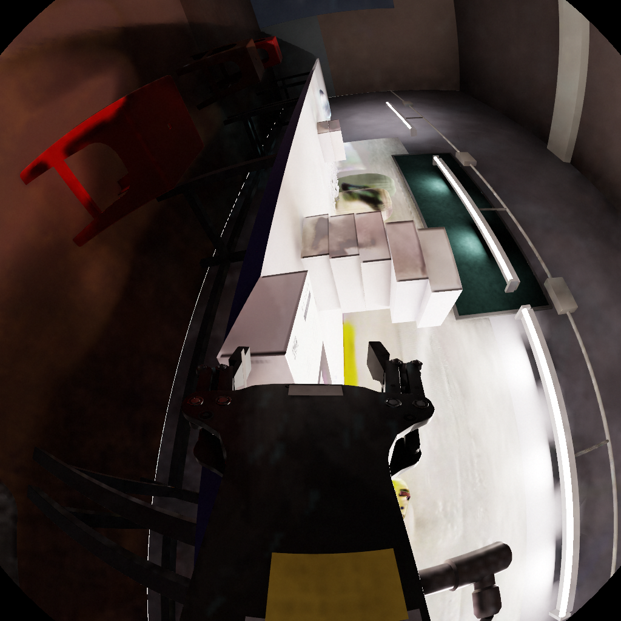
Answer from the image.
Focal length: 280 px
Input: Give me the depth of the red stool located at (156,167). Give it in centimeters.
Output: 52.9 centimeters.
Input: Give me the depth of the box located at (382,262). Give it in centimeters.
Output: 42.4 centimeters.
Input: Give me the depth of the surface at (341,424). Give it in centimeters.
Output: 8.1 centimeters.
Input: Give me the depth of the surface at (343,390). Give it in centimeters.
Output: 10.0 centimeters.
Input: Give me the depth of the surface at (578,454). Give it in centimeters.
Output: 55.3 centimeters.
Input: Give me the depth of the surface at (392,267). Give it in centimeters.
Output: 41.7 centimeters.
